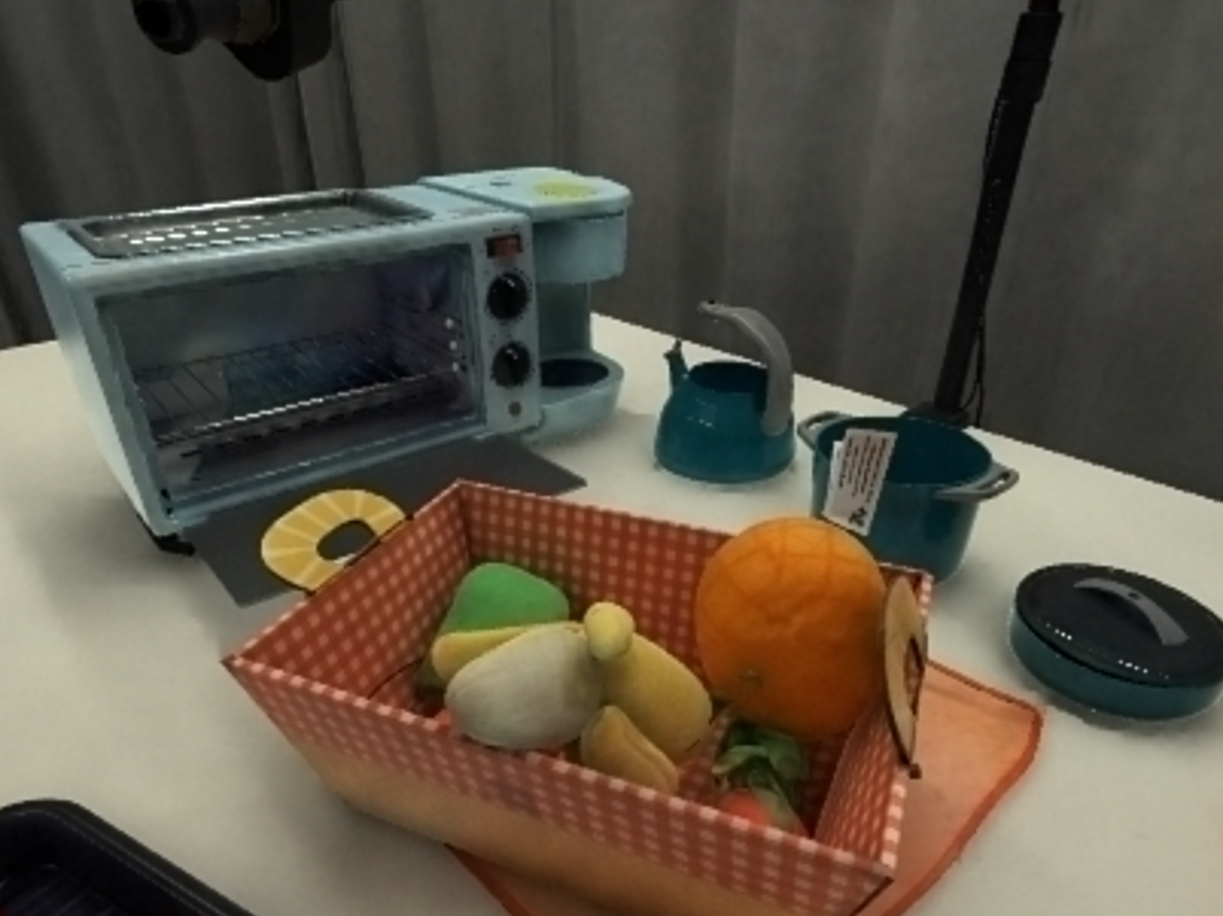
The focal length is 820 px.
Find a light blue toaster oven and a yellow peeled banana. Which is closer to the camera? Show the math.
Light blue toaster oven: pixel (387, 397), depth: about 69.2 cm
Yellow peeled banana: pixel (573, 680), depth: about 29.3 cm
Comparison: 29.3 < 69.2
Answer: yellow peeled banana
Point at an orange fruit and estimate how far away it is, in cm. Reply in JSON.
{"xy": [768, 640], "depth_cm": 33.8}
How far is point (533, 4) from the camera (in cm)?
136.0
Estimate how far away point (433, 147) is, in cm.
166.9
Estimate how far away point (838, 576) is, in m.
0.340
